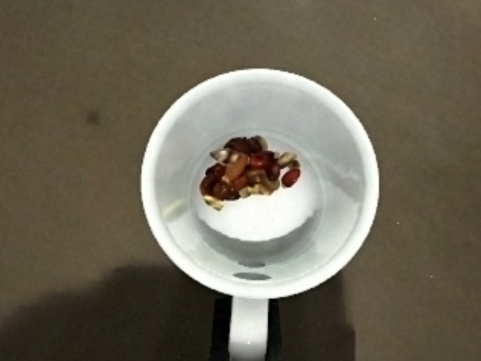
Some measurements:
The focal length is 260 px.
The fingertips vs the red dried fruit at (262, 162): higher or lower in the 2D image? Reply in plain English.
The fingertips are lower in the 2D image.
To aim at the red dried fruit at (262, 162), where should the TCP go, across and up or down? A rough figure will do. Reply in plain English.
Aligning the claw with the red dried fruit at (262, 162) in the gripper frame takes 1 centimeter to the right and 4 centimeters up.
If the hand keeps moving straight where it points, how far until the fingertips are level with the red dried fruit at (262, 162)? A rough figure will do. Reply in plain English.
The approach depth from the fingertips to the red dried fruit at (262, 162) is about 7 centimeters.
